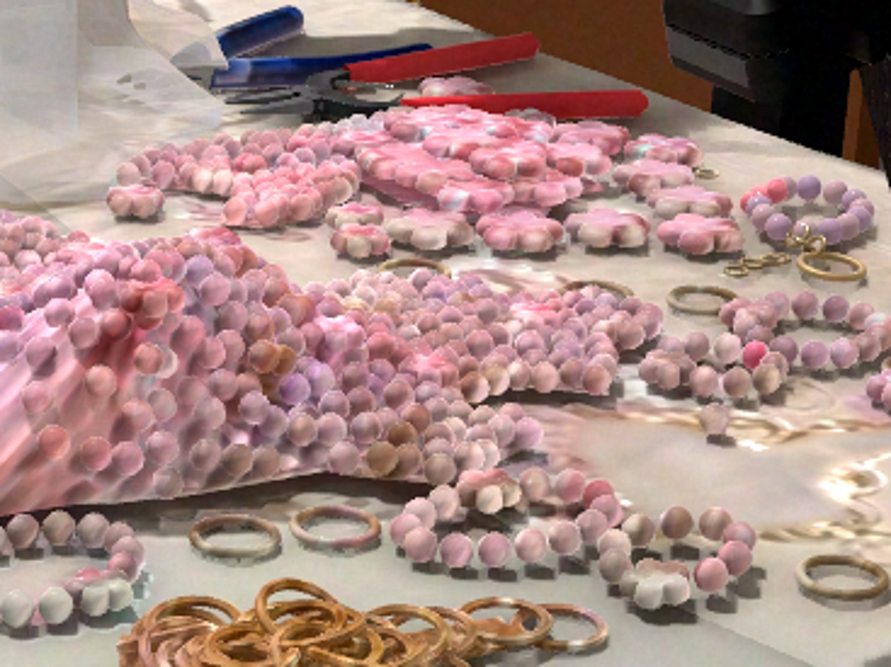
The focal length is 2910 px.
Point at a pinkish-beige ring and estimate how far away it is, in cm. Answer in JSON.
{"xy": [311, 542], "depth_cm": 71.4}
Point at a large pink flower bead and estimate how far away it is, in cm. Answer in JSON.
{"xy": [588, 226], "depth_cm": 92.1}
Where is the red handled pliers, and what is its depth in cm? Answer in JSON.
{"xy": [290, 103], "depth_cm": 103.5}
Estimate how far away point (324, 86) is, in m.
1.05
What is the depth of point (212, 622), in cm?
66.0
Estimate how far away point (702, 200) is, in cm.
95.2
